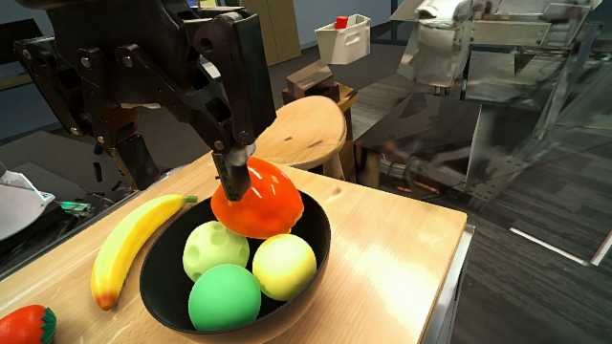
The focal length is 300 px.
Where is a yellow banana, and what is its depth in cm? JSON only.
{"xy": [105, 273], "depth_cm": 31.5}
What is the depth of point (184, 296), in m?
0.290
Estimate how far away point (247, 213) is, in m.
0.265
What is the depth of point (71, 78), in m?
0.186
